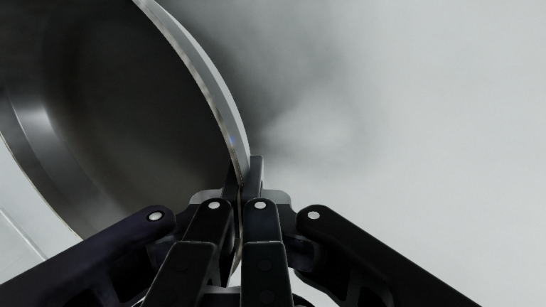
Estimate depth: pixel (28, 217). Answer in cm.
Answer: I'd say 35 centimetres.
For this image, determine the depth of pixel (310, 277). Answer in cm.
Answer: 10 centimetres.
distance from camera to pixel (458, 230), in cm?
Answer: Pixel (458, 230) sits about 13 centimetres away.
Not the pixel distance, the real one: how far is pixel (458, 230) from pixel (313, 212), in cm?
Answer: It comes to 8 centimetres.
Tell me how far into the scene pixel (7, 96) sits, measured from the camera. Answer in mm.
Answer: The camera is 194 millimetres from pixel (7, 96).
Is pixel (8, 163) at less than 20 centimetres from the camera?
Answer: no
